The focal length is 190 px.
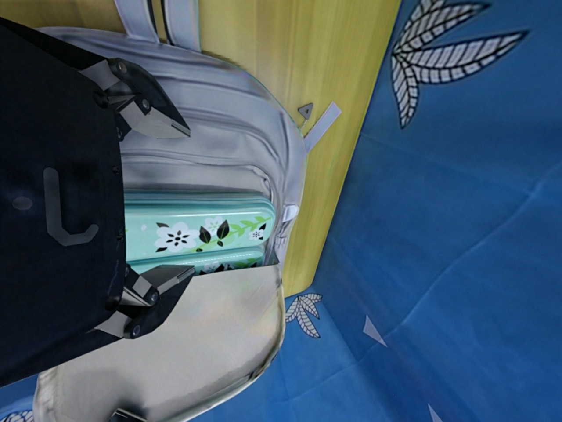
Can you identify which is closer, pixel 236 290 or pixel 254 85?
pixel 254 85

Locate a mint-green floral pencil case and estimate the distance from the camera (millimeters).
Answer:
[148, 223], 189 millimeters

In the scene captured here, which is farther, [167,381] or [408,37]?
[408,37]

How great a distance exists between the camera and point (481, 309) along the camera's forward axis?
215mm

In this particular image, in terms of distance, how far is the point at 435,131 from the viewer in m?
0.222

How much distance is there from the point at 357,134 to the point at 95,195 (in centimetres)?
34.4

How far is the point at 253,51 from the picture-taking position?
0.202 metres

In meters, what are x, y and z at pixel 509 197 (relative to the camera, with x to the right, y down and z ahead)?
(0.212, -0.013, 0.174)

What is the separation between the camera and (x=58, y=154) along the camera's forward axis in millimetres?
52

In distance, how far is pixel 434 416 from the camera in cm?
28.2

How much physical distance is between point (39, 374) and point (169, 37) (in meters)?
0.308

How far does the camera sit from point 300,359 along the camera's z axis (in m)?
0.470

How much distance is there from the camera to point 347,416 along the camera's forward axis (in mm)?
387

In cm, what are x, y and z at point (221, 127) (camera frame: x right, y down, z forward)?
(-6.1, -8.5, 19.2)

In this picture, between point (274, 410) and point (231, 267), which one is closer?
point (231, 267)

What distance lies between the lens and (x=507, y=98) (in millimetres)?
170

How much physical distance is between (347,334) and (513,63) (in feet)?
1.715

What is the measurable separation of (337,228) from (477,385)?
11.28 inches
